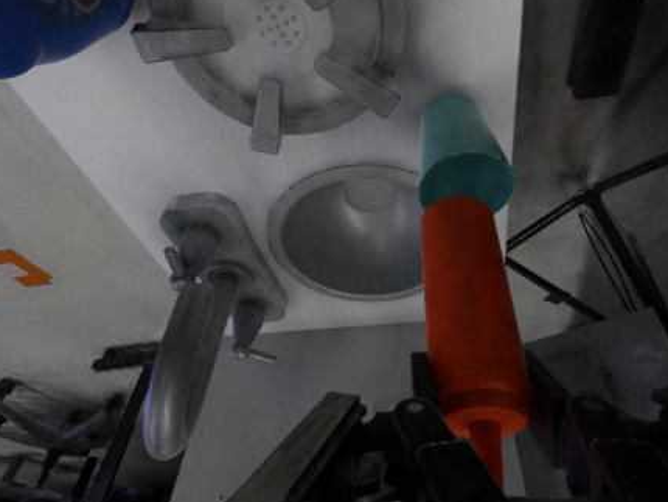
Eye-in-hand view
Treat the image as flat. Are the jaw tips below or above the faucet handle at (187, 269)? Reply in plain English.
In the image, the jaw tips are below the faucet handle at (187, 269).

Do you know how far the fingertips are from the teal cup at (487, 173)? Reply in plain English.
The fingertips are 12.1 cm from the teal cup.

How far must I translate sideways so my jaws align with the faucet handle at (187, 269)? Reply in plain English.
For the faucet handle at (187, 269): 16.9 cm left.

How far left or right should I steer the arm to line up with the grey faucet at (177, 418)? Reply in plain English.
About 13.7 cm left, I think.

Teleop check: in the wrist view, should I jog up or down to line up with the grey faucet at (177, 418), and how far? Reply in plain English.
You need 4.8 cm down.

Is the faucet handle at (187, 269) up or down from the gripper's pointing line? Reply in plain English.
It's up in the gripper's frame.

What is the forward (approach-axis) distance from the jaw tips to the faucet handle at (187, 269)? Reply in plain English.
Roughly 12.6 cm ahead of the tips.

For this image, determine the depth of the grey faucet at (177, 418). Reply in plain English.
About 21.4 cm from the camera.

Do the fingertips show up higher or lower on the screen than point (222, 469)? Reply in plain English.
In the photo, the fingertips appear higher than point (222, 469).

